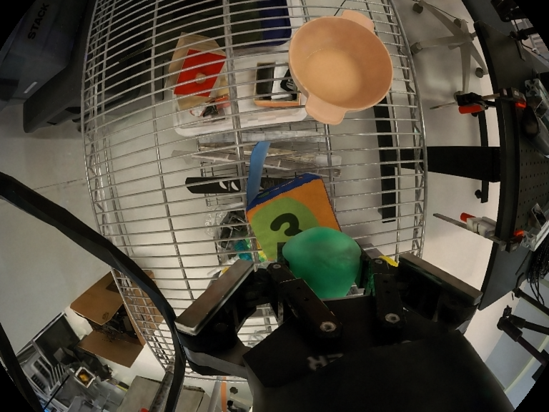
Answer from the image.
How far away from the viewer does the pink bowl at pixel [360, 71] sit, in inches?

9

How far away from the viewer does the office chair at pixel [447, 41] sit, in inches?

26

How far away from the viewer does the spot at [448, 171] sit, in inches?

19

